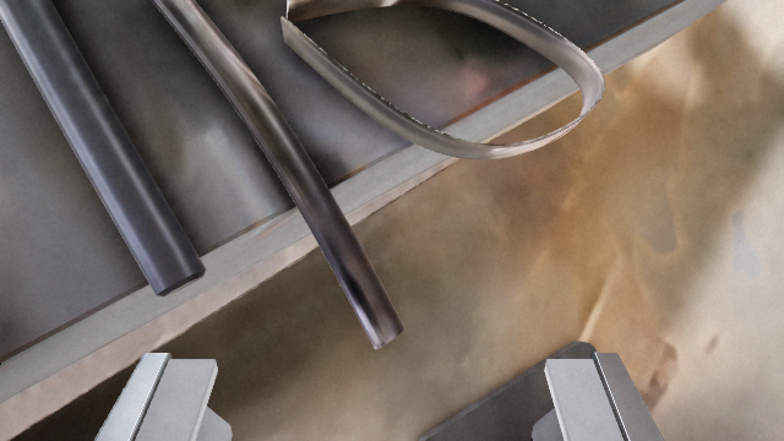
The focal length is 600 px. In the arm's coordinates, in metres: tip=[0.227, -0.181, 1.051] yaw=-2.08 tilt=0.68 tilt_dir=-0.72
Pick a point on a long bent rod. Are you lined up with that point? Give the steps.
Long bent rod: at (317, 219)
Going straight down, the gripper lands at: (298, 282)
Gap right in the image ≈ -0.005 m (measured parallel to the ground, though from here the point appears right of the landing spot)
Gap up in the image ≈ 0.042 m
Image right, in the arm's axes = (cos(yaw), sin(yaw)) = (cos(-2.08), sin(-2.08)) = (-0.487, -0.873)
Image up, in the arm's axes = (-sin(yaw), cos(yaw)) = (0.873, -0.487)
Move = gap right × image right + gap up × image up = -0.005 × (-0.487, -0.873) + 0.042 × (0.873, -0.487) = (0.039, -0.016) m
New position = tip + move = (0.227, -0.181) + (0.039, -0.016) = (0.266, -0.197) m
Distance to move = √(0.039² + (-0.016)²) = 0.042 m
Lined up (within 0.02 m)? 0.042 ≥ 0.02, so no
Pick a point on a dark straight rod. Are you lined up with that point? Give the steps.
Dark straight rod: at (50, 54)
Going straight down, the gripper lands at: (298, 282)
Gap right in the image ≈ -0.116 m
Gap up in the image ≈ 0.108 m
Image right, in the arm's axes = (cos(yaw), sin(yaw)) = (cos(-2.08), sin(-2.08)) = (-0.487, -0.873)
Image up, in the arm's axes = (-sin(yaw), cos(yaw)) = (0.873, -0.487)
Move = gap right × image right + gap up × image up = -0.116 × (-0.487, -0.873) + 0.108 × (0.873, -0.487) = (0.151, 0.049) m
New position = tip + move = (0.227, -0.181) + (0.151, 0.049) = (0.378, -0.132) m
Distance to move = √(0.151² + 0.049²) = 0.159 m
Lined up (within 0.02 m)? 0.159 ≥ 0.02, so no
